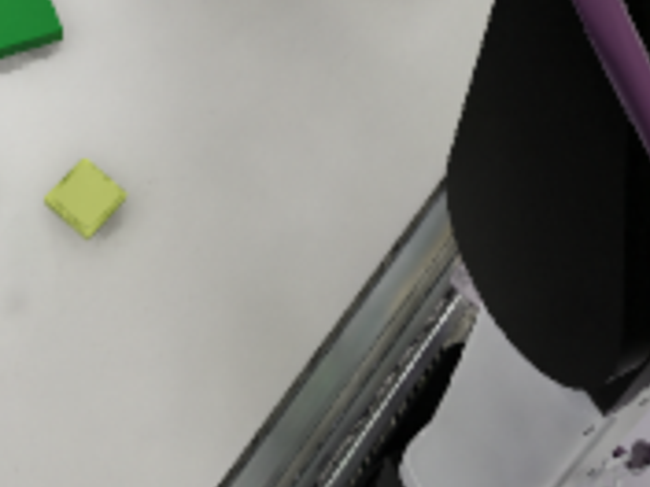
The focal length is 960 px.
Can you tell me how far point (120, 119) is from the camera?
0.549 meters

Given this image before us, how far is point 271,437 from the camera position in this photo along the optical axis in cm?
56.6

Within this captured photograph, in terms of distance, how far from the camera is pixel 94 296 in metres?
0.534

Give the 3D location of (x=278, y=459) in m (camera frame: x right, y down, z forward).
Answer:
(-0.027, 0.123, 0.566)

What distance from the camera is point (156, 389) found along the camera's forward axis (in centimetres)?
53.8

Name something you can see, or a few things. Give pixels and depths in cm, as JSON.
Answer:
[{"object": "small yellow green toy brick", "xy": [86, 204], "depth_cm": 51.5}]

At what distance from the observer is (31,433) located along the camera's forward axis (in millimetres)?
517

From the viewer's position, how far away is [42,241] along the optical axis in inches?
20.84

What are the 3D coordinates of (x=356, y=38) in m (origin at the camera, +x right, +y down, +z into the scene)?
(0.019, -0.129, 0.595)

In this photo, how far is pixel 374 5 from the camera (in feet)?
1.972

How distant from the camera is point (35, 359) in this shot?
0.522 metres
